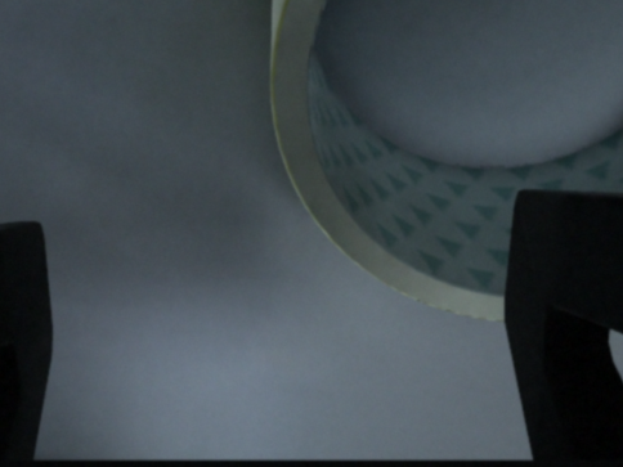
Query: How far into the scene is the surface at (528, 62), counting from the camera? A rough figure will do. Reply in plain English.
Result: In camera coordinates, the surface at (528, 62) has a depth of 8 inches.
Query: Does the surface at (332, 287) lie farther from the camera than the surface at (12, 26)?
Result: Yes
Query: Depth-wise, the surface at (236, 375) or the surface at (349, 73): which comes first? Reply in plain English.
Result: In this photo, of the surface at (236, 375) and the surface at (349, 73), the one closer to the camera is the surface at (349, 73).
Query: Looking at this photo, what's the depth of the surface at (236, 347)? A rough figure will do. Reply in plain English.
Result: Relative to the camera, the surface at (236, 347) sits at a depth of 9 inches.
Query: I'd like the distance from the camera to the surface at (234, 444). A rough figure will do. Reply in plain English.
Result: The depth of the surface at (234, 444) is 10 inches.
